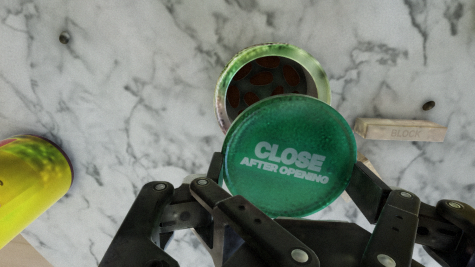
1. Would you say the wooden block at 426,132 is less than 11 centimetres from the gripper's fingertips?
nope
